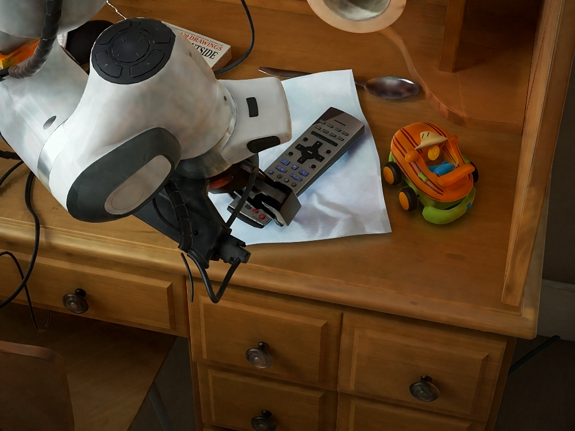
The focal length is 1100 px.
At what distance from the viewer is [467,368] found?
3.863ft

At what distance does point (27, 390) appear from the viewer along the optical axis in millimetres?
1128

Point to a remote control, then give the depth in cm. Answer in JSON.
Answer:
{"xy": [309, 157], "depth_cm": 124.9}

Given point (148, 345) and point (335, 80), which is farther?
point (148, 345)

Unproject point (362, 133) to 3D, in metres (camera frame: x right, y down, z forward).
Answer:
(0.088, -0.096, 1.286)

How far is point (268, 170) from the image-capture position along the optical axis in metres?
1.241

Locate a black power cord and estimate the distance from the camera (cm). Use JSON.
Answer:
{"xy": [228, 67], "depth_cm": 134.3}

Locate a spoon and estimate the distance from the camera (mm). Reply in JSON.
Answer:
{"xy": [408, 87], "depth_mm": 1364}

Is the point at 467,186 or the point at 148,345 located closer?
the point at 467,186

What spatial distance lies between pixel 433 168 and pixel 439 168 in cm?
2.3

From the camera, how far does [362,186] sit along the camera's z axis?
1238mm

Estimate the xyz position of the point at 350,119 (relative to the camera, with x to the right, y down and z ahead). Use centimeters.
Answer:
(7.3, -11.3, 128.7)

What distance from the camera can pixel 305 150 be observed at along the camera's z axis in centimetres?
125.6

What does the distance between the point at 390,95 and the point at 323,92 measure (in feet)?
0.273

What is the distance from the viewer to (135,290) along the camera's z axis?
123.3 cm

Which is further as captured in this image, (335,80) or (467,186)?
(335,80)

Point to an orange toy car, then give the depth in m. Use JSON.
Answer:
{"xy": [416, 158], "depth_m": 1.207}

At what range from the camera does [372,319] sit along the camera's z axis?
46.05 inches

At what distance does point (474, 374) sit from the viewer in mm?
1181

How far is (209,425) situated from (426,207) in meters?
0.444

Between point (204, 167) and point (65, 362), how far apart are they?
2.006 feet
